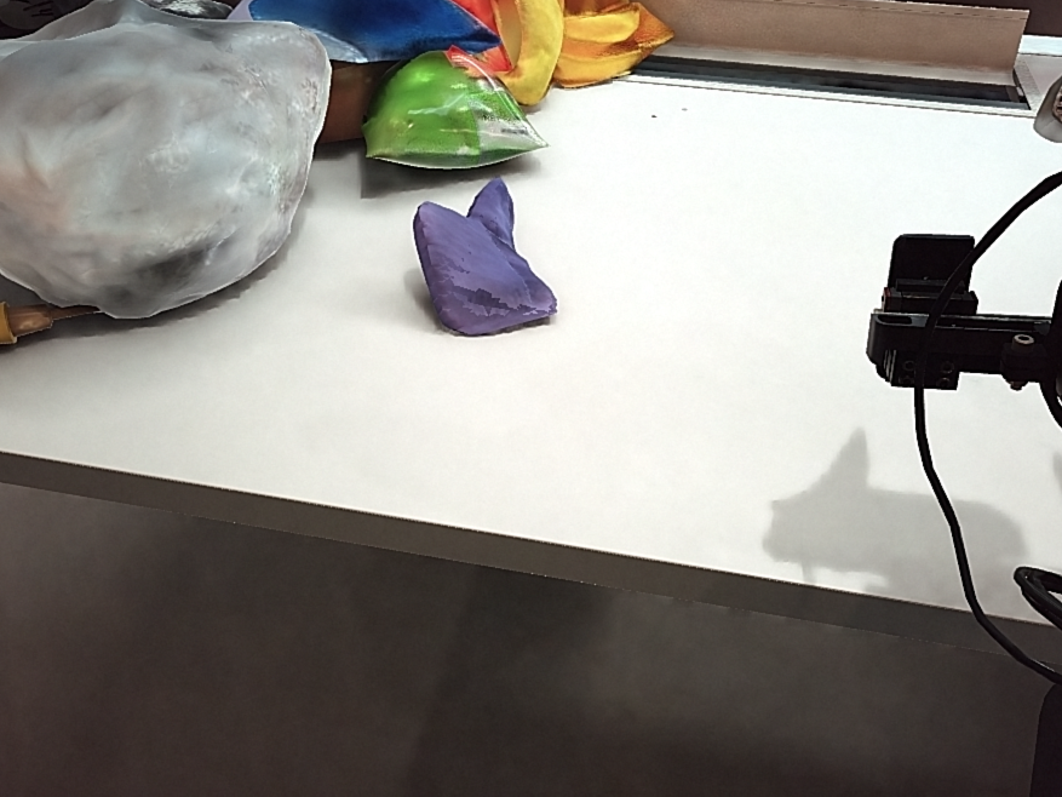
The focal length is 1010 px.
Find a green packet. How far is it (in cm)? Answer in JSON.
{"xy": [424, 108], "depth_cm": 71.2}
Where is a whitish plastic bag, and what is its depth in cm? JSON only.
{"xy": [70, 128], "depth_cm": 52.4}
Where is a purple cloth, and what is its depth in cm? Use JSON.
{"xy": [476, 250], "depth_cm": 60.6}
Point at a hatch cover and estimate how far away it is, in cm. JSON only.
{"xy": [878, 44], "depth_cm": 94.5}
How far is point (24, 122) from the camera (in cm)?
52.6
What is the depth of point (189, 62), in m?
0.56
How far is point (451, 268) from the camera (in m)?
0.59
